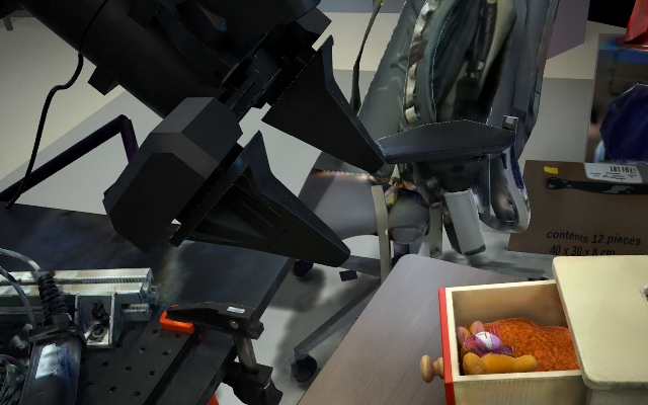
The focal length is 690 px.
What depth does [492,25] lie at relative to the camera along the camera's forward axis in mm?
1238

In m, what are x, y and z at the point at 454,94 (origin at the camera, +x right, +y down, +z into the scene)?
(0.246, -0.204, 1.305)

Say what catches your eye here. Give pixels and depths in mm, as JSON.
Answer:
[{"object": "black rounded cylinder", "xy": [39, 386], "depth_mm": 565}]

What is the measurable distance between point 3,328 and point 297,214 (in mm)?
534

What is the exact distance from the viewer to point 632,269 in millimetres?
591

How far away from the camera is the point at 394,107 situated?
1.42m

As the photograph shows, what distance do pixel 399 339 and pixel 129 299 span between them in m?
0.27

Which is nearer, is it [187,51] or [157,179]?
[157,179]

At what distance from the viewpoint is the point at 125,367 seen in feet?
2.12

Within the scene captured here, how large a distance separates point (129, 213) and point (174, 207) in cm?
2.1

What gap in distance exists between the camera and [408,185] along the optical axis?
4.639 feet

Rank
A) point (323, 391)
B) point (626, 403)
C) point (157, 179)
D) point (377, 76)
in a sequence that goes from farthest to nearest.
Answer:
point (377, 76) > point (323, 391) > point (626, 403) > point (157, 179)

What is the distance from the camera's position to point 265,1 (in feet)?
0.95

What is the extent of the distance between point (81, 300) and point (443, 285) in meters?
0.39

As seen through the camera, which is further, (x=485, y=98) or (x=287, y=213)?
(x=485, y=98)

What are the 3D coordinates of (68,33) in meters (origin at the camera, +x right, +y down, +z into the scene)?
(-0.118, -0.078, 0.318)

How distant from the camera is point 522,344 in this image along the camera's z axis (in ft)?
1.93

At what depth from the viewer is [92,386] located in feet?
2.07
